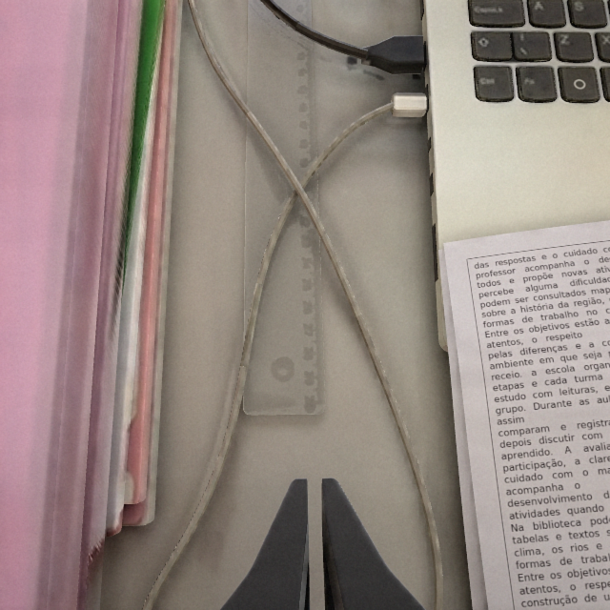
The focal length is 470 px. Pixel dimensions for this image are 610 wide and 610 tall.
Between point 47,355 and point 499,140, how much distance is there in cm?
19.6

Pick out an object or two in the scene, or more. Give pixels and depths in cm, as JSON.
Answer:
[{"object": "paper sheet", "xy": [474, 553], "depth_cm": 17.0}]

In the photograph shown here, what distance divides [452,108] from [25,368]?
197mm

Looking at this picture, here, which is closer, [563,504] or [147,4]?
[563,504]

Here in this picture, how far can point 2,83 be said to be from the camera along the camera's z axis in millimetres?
162

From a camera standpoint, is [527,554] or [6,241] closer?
[6,241]

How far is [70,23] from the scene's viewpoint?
0.168 metres

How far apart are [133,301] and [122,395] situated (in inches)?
1.41

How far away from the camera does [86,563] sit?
0.145m

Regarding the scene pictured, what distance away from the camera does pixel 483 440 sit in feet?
0.570

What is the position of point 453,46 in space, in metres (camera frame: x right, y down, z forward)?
(0.069, -0.121, 0.222)

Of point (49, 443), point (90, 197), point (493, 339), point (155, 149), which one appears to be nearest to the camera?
point (49, 443)

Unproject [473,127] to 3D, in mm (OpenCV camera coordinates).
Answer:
(75, -79, 211)

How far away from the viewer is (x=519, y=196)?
20.2cm

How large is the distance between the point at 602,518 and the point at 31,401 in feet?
0.633

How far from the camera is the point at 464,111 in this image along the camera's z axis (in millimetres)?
213

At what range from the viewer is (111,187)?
7.03 inches

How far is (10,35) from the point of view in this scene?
167mm
